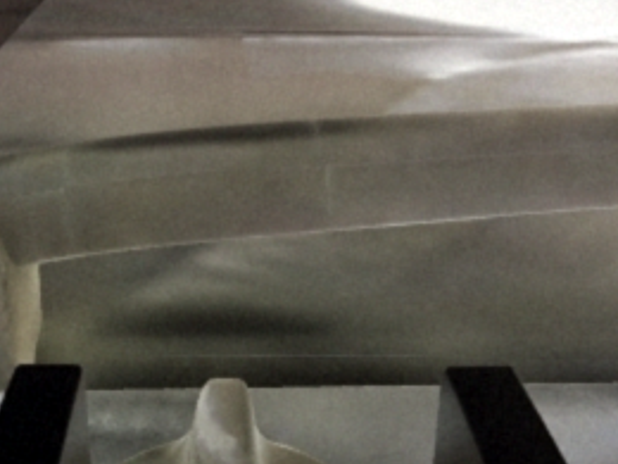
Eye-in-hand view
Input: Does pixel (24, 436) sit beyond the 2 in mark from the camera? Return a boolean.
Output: True
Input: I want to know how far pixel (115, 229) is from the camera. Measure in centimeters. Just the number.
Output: 20.0
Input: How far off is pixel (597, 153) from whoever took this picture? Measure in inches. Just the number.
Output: 8.0
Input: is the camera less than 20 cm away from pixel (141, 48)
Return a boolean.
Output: False
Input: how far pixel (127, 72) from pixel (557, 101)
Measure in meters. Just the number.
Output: 0.184
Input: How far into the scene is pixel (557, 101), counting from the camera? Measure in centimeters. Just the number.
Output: 43.9
